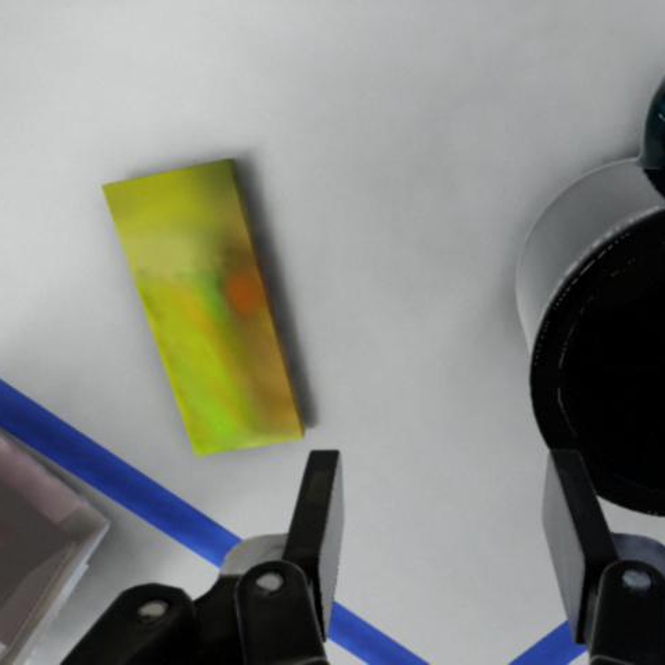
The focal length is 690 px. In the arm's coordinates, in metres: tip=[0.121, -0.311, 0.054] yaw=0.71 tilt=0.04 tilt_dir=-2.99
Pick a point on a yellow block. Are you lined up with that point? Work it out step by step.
Yellow block: at (201, 313)
Going straight down, the gripper lands at: (440, 285)
Offset right in the picture ≈ -0.097 m
Offset up in the picture ≈ -0.009 m
Picture right, in the arm's axes = (cos(yaw), sin(yaw)) = (cos(0.71), sin(0.71)) = (0.758, 0.652)
Picture up, in the arm's axes = (-sin(yaw), cos(yaw)) = (-0.652, 0.758)
Move = offset right · picture right + offset up · picture up = -0.097 · (0.758, 0.652) + (-0.009) · (-0.652, 0.758) = (-0.068, -0.070) m
Goal = tip + move = (0.121, -0.311) + (-0.068, -0.070) = (0.053, -0.381) m
Length of the move = √((-0.068)² + (-0.070)²) = 0.098 m
Lined up (within 0.02 m)? 0.098 ≥ 0.02, so no
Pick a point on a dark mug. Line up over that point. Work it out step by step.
Dark mug: at (650, 371)
Going straight down, the gripper lands at: (440, 285)
Offset right in the picture ≈ 0.088 m
Offset up in the picture ≈ -0.031 m
Picture right, in the arm's axes = (cos(yaw), sin(yaw)) = (cos(0.71), sin(0.71)) = (0.758, 0.652)
Picture up, in the arm's axes = (-sin(yaw), cos(yaw)) = (-0.652, 0.758)
Move = offset right · picture right + offset up · picture up = 0.088 · (0.758, 0.652) + (-0.031) · (-0.652, 0.758) = (0.087, 0.034) m
Goal = tip + move = (0.121, -0.311) + (0.087, 0.034) = (0.208, -0.277) m
Length of the move = √(0.087² + 0.034²) = 0.093 m
Lined up to begin with (within 0.02 m)? 0.093 ≥ 0.02, so no
